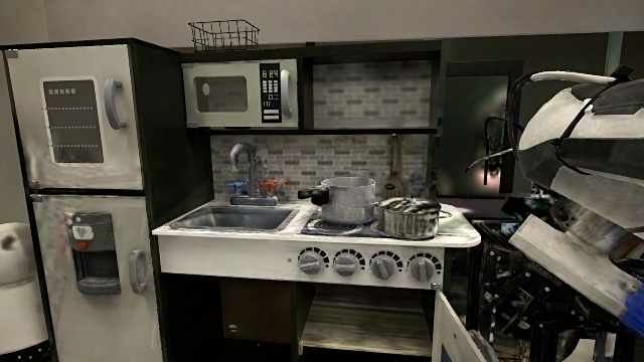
**distance camera the microwave door at <234, 85>
Tell me briefly.**
From the lens, the microwave door at <234, 85> is about 80.0 cm away.

**Tell me how long the microwave door at <234, 85> is, end to end. Tell me briefly.**
The longest side of the microwave door at <234, 85> is approximately 27.3 cm.

**What's the camera depth reading for the fridge door at <85, 265>? Tell me briefly.**
The camera is separated from the fridge door at <85, 265> by 79.1 cm.

**What's the z-distance of the metal pot at <408, 229> from the camera? Tell me briefly.**
The metal pot at <408, 229> appears at a camera distance of 62.9 cm.

**Would a ruler show the microwave door at <234, 85> as wider than 26 cm?**
no

